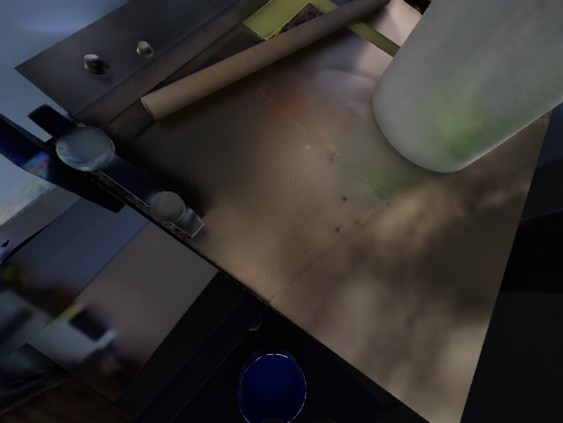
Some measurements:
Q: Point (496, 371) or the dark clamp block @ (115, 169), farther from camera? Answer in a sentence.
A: Of point (496, 371) and the dark clamp block @ (115, 169), the more distant from the viewpoint is point (496, 371).
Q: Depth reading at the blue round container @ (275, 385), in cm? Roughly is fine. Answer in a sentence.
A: Seen from the camera, the blue round container @ (275, 385) lies at a depth of 41 centimetres.
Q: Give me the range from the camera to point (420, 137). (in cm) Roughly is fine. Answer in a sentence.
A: From where the picture was taken, point (420, 137) is about 15 centimetres away.
